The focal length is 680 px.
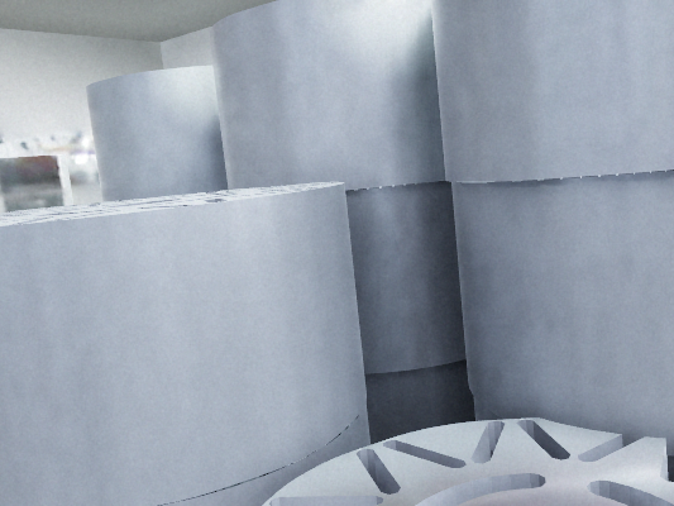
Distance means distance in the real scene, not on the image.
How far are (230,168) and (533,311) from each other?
87 millimetres

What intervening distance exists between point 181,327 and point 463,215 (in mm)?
54

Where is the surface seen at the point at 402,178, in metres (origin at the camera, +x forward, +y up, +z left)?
(0.143, 0.016, -0.014)

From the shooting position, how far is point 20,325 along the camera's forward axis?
92 millimetres

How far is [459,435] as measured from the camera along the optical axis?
0.105 meters

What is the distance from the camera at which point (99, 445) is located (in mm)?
94

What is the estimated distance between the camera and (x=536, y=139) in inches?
3.88

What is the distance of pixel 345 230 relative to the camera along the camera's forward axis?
0.120 metres

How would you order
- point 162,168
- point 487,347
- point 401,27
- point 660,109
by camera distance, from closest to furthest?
point 660,109, point 487,347, point 401,27, point 162,168

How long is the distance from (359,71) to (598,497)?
9.3 centimetres

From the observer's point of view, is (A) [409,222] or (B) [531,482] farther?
(A) [409,222]

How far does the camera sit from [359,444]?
12.0 cm

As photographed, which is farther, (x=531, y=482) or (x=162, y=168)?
(x=162, y=168)

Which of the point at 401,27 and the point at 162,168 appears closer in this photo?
the point at 401,27

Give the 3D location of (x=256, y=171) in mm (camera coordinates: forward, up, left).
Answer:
(154, 18, 18)

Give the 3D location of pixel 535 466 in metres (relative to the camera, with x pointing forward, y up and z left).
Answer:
(0.092, -0.029, -0.027)

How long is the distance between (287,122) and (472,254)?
0.052 metres

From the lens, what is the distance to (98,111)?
0.215 meters

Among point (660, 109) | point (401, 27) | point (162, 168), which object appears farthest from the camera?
point (162, 168)

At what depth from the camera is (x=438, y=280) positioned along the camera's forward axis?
0.149 m

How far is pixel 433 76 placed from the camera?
14.3 cm

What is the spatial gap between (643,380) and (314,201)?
5.5cm

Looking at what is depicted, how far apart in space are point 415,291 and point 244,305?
59 millimetres
